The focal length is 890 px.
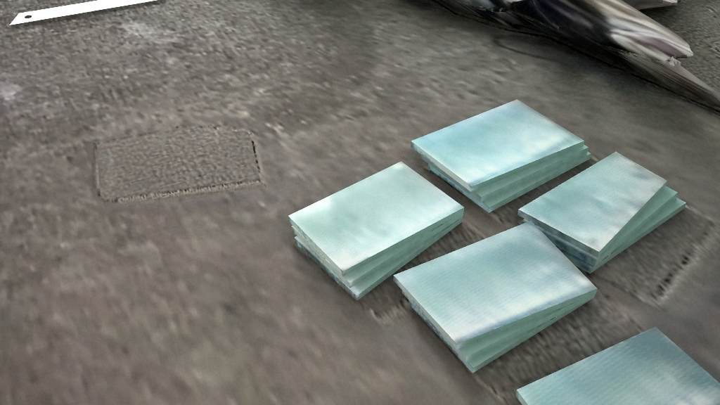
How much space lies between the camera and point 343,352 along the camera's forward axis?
0.372 m

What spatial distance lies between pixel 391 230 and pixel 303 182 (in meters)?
0.067

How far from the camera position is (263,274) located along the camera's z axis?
0.408 m

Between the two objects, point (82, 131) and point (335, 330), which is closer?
point (335, 330)

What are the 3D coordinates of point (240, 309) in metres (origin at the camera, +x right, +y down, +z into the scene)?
(-0.053, 0.047, 0.391)

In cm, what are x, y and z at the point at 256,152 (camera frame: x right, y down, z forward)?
(-5.6, -2.7, 48.0)

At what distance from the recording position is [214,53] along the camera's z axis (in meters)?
0.561

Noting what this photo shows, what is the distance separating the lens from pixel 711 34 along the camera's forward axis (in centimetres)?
58.1

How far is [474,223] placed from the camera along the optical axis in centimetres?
43.5

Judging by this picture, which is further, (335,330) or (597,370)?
(335,330)

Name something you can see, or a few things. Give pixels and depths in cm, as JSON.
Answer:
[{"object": "glass pane", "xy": [596, 197], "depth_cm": 43.2}]

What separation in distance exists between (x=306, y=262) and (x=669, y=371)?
0.164 m

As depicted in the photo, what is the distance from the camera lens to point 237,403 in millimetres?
352

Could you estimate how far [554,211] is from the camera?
424 mm

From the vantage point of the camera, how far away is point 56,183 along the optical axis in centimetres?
45.9

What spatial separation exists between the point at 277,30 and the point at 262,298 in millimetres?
244

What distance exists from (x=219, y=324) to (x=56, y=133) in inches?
7.02

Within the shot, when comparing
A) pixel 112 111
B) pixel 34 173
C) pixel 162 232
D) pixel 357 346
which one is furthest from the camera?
pixel 112 111
